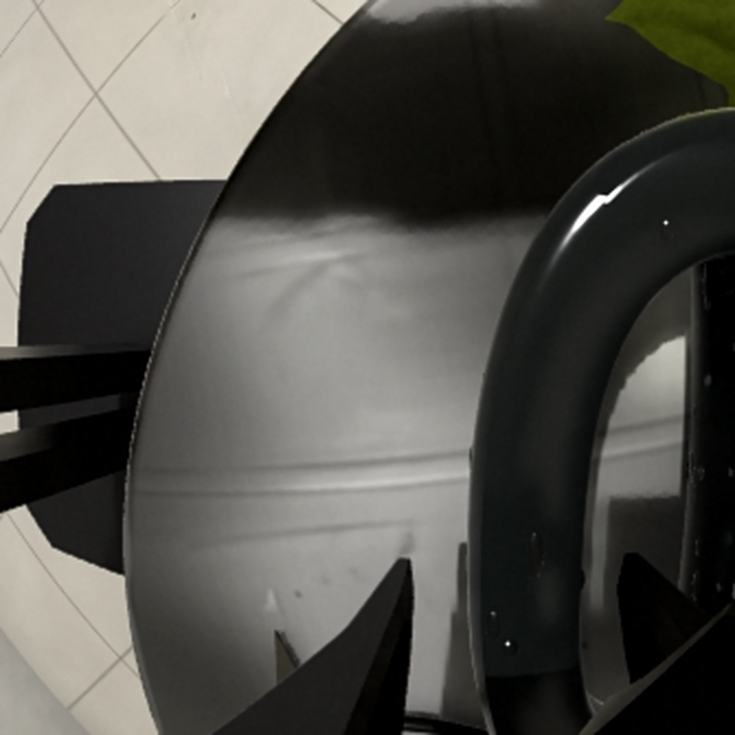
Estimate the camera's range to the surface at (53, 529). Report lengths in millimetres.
824 mm

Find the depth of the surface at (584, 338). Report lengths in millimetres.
101 mm

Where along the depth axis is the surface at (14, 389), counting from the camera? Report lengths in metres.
0.456 m

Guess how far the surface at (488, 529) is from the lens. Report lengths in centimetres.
10.9 cm

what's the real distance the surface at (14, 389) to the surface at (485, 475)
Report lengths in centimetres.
50.5 cm

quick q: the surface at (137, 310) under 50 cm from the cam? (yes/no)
no

